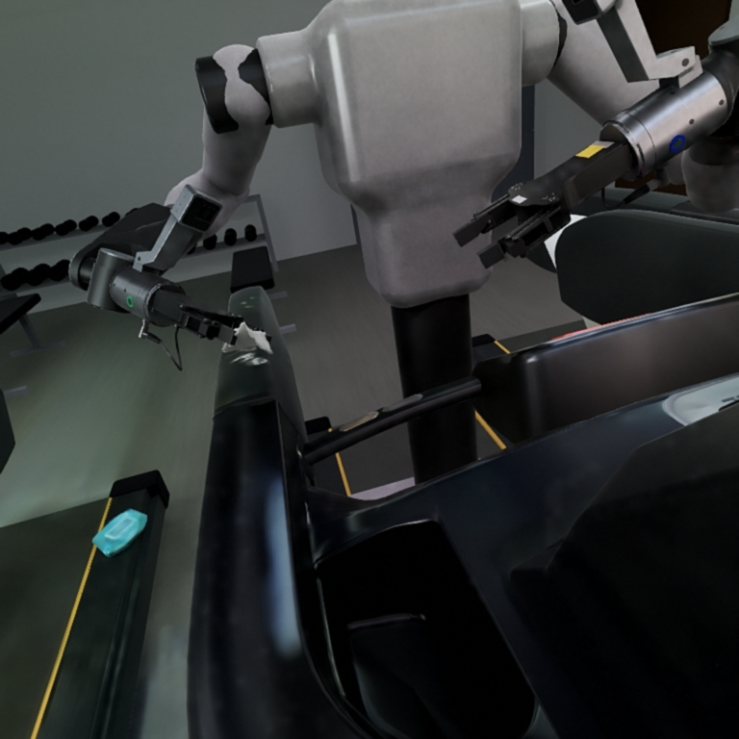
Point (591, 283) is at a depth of 1179 mm.
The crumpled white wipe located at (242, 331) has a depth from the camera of 488 mm.
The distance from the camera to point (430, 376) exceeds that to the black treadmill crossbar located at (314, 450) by 255 mm.
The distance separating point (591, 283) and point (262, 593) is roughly 1112 mm.
